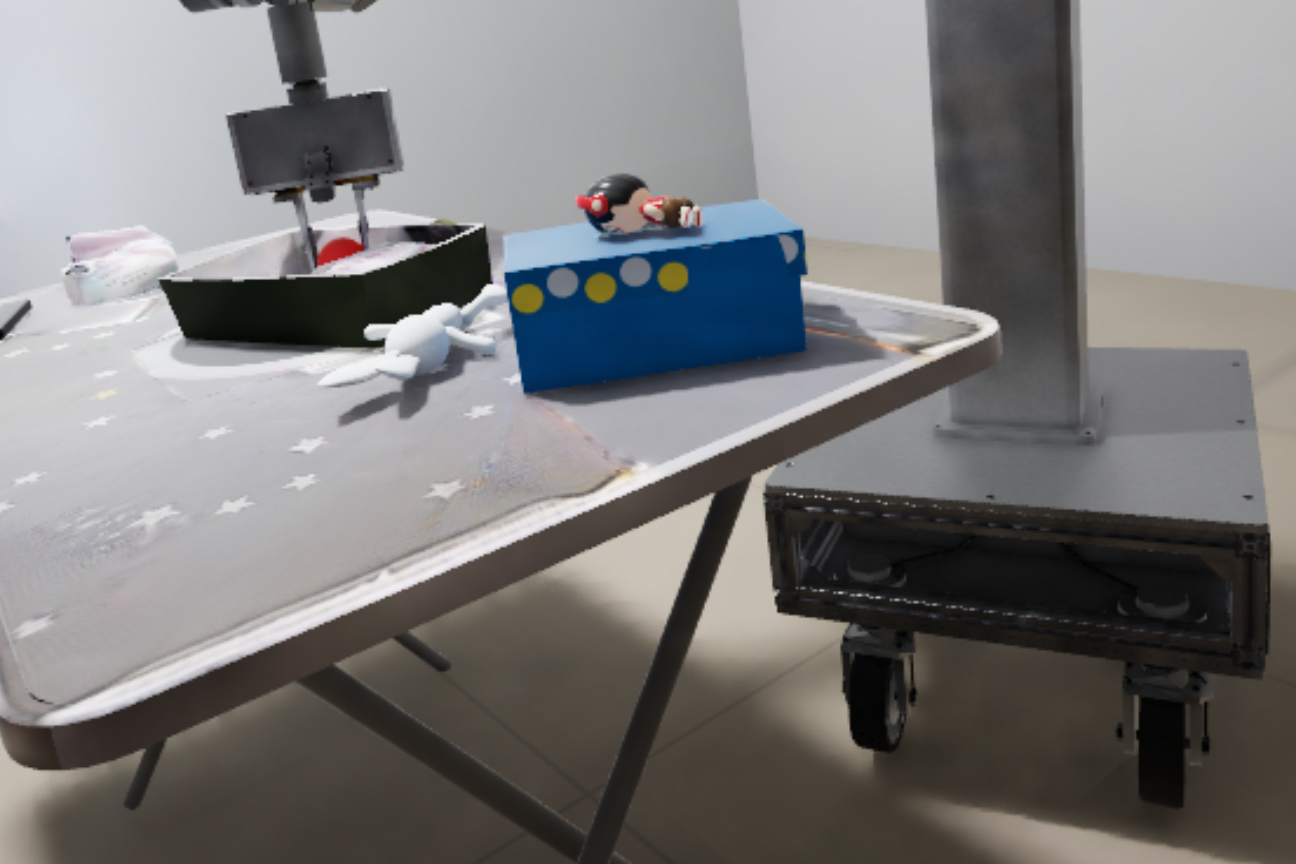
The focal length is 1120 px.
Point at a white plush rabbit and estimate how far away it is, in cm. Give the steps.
Pixel: (437, 327)
Opposite edges: (405, 319), (423, 373)
Apparent span = √((423 - 405)² + (373 - 319)²) = 57 px
Actual span ≈ 4.7 cm
Depth = focal length × actual span / apparent span = 1120 × 4.7 / 57 = 92.4 cm
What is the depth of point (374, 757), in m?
1.631
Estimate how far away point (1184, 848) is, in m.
1.255
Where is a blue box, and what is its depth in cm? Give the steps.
Pixel: (592, 332)
Opposite edges: (510, 314), (807, 270)
Apparent span = √((807 - 510)² + (314 - 270)²) = 300 px
Actual span ≈ 22.0 cm
Depth = focal length × actual span / apparent span = 1120 × 22.0 / 300 = 82.1 cm
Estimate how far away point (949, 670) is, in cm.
162.7
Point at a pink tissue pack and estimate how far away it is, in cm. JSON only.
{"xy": [123, 268], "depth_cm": 141.5}
